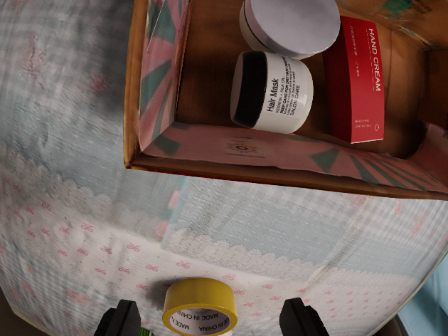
Relative to where the hand is now, is the red box at (348, 77) left or right? Use a full sentence. -> In the photo, the red box at (348, 77) is found to the right of the gripper.
Where is the spot at pixel (434, 164) relative to my fingertips, in my own frame? Use a full sentence. -> To land the fingertips on the spot at pixel (434, 164), translate the gripper 25.1cm to the right, 6.3cm up and 6.0cm forward.
The yellow tape roll at (178, 315) right of the gripper? Write 1 for yes and 0 for no. -> 0
Is the spot at pixel (297, 152) left or right of the robot hand? Use a full sentence. -> Relative to the gripper, the spot at pixel (297, 152) is on the right.
Up or down, going by the wrist camera, to point the end effector at the yellow tape roll at (178, 315)? Use a full sentence. -> In the wrist camera frame, the gripper points at the yellow tape roll at (178, 315) by going down.
Estimate the camera's range to the yellow tape roll at (178, 315). Use a full sentence. -> The yellow tape roll at (178, 315) is at a depth of 24.0cm.
How much does the wrist need to advance for the fingertips to be even with the spot at pixel (297, 152)? Use a full sentence. -> In the pointing direction, the distance still to close between the jaws and the spot at pixel (297, 152) is 4.7cm.
